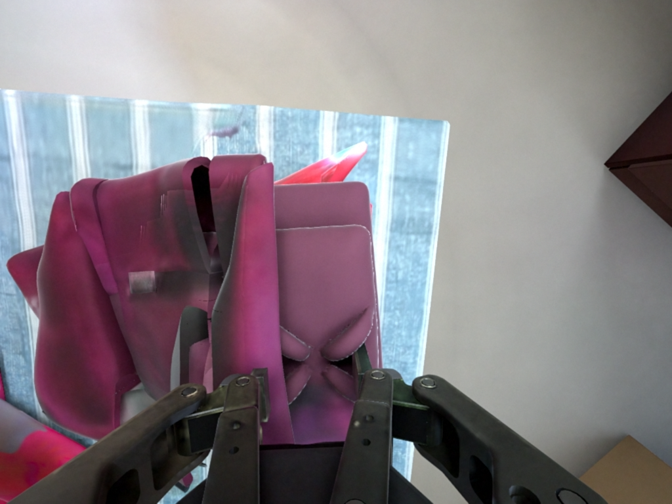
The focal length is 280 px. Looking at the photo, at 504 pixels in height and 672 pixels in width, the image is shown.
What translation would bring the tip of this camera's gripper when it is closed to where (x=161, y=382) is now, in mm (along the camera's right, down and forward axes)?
(-105, 29, 27)

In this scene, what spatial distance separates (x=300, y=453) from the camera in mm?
79

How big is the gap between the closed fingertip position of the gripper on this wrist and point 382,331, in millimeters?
246

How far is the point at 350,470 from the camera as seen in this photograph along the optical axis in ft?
0.213

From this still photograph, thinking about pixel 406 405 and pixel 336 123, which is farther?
pixel 336 123

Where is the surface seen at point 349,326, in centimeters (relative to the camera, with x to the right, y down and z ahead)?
(0.7, 3.9, 14.4)

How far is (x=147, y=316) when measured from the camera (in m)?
0.177

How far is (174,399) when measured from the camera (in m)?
0.099

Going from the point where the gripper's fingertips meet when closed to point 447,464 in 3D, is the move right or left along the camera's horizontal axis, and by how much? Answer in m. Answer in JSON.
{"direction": "right", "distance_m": 0.049}

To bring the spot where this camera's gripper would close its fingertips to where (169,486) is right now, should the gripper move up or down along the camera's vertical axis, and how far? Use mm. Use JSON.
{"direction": "down", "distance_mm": 20}

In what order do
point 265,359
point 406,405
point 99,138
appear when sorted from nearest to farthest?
point 406,405 → point 265,359 → point 99,138

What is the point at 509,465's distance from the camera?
0.070 metres

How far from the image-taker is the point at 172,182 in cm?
13.7

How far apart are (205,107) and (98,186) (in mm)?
210

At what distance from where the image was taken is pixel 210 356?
6.00 inches

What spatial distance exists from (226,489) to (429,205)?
0.352 m

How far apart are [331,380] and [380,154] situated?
286 millimetres

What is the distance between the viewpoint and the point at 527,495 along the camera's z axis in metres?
0.064

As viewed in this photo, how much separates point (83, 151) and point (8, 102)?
0.097 meters

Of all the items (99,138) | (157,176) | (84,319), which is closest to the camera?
(157,176)

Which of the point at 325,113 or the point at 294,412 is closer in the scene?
the point at 294,412

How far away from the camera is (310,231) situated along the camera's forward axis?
0.155 m

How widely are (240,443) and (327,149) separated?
0.327 metres

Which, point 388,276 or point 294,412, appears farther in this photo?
point 388,276

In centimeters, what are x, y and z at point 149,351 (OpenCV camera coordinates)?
(-12.3, 6.6, 18.3)

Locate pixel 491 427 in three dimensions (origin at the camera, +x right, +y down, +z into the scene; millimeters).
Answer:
(46, 52, 82)

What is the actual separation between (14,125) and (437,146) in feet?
1.695
